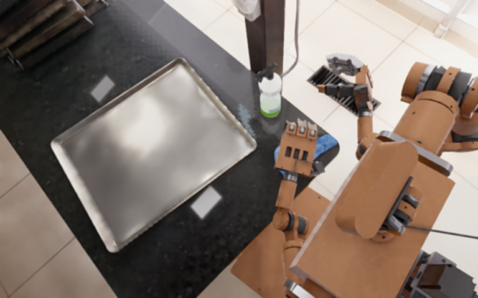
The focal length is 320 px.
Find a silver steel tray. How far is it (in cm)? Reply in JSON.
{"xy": [170, 118], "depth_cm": 135.5}
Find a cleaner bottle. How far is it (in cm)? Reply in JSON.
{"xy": [271, 102], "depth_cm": 120.2}
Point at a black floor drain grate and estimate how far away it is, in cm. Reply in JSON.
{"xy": [315, 73], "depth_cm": 229.0}
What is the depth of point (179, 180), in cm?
124.6
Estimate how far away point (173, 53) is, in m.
1.485
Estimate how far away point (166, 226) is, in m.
1.185
